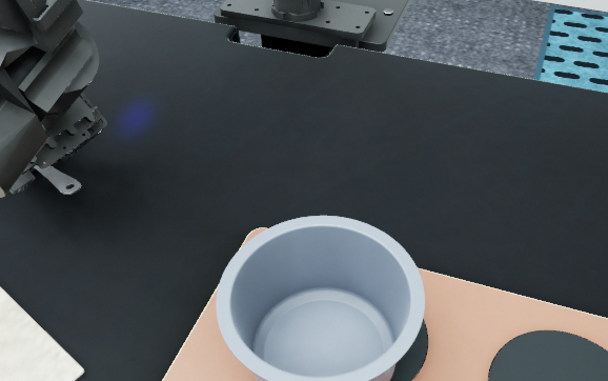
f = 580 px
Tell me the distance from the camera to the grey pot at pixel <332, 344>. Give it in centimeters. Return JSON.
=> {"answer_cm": 41.1}
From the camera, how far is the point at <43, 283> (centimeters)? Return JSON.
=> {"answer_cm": 48.1}
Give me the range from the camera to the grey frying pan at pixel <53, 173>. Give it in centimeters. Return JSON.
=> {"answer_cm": 51.6}
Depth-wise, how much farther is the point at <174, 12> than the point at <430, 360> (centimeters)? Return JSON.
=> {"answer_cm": 194.6}
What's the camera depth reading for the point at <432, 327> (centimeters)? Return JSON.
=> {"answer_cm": 42.3}
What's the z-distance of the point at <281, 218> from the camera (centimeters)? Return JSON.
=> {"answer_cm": 52.3}
